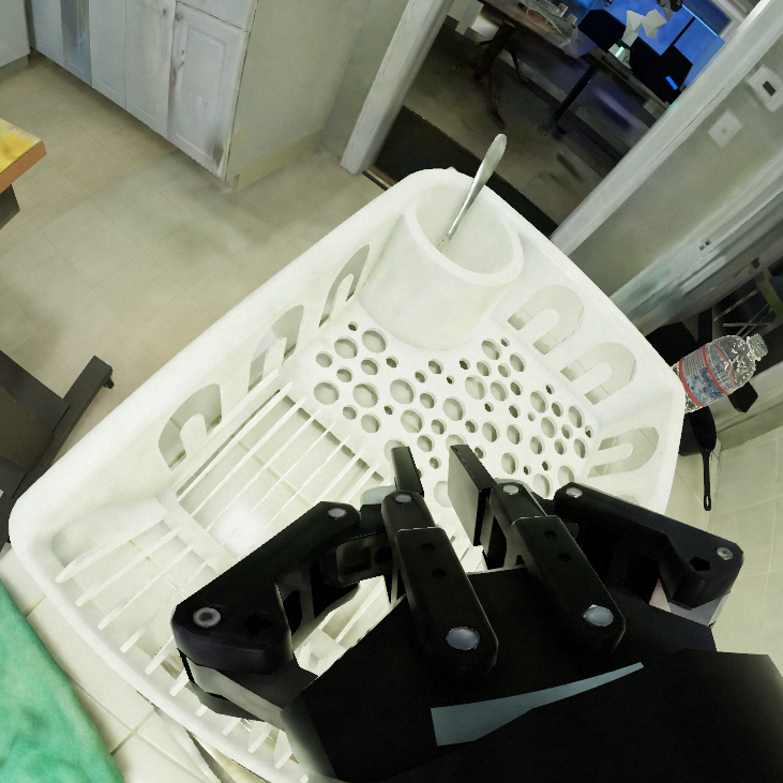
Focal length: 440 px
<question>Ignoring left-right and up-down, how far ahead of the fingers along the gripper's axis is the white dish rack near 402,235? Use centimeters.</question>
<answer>20.0</answer>
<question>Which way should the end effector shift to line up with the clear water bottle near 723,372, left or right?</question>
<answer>right</answer>
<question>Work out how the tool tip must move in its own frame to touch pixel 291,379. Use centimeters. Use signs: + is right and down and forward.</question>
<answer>-7.2, 1.2, 18.9</answer>
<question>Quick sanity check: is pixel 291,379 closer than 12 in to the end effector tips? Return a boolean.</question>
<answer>true</answer>
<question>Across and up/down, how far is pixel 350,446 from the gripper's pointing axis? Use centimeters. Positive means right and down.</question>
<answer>-2.5, 5.9</answer>
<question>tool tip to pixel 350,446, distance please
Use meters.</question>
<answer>0.179</answer>
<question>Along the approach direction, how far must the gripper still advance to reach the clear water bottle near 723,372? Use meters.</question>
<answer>0.185</answer>
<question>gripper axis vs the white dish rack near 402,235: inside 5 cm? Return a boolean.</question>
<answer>false</answer>
